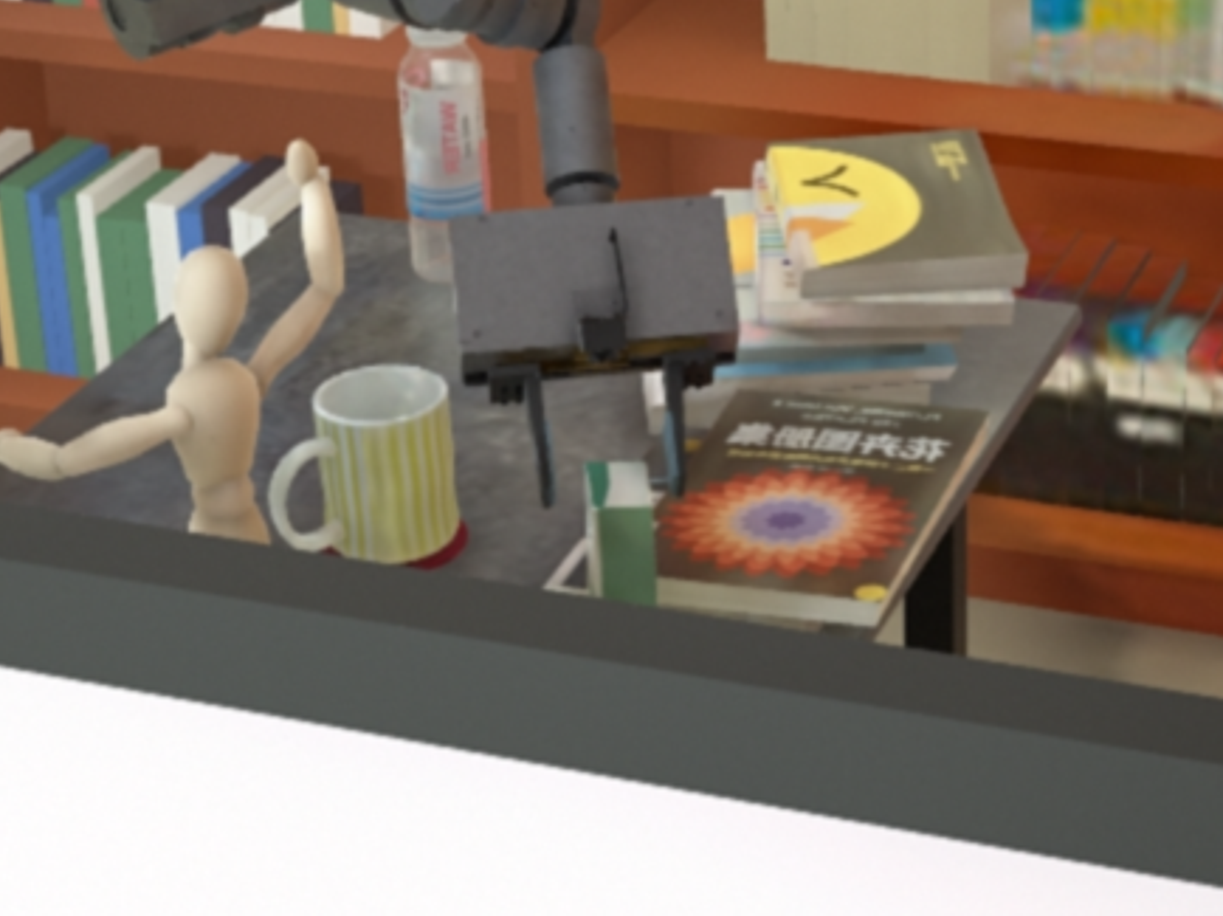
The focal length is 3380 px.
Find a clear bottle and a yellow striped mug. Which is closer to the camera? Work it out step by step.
Clear bottle: at (438, 111), depth ≈ 230.9 cm
Yellow striped mug: at (395, 412), depth ≈ 202.9 cm
Comparison: 202.9 < 230.9
Closer to the camera: yellow striped mug
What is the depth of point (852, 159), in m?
2.265
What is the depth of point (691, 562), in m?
1.895
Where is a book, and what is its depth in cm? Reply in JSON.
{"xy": [810, 356], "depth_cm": 215.0}
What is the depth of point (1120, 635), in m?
3.359
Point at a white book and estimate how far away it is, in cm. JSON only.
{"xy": [962, 302], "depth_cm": 211.4}
